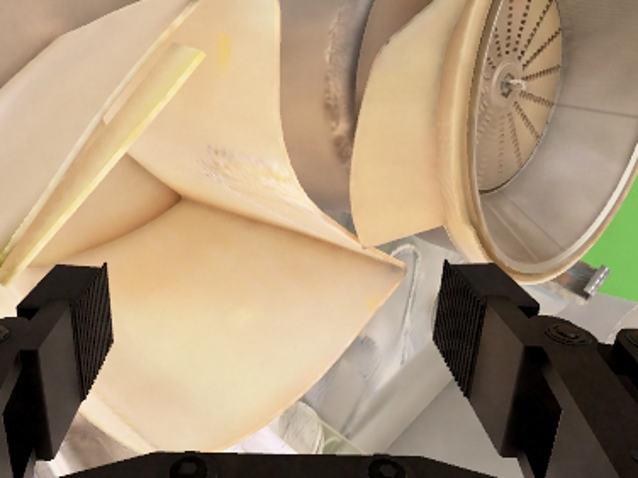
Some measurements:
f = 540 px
1. the camera and the point at (499, 226) more than 40 centimeters apart?
nope
2. What's the distance from my viewpoint to the point at (547, 92)? Report lengths in cm. Tell me briefly.
Close to 32.7 centimeters.
3. I want to know how far the point at (340, 277) is from the camera. Report lengths in cm. Tell me briefly.
Roughly 29.3 centimeters.
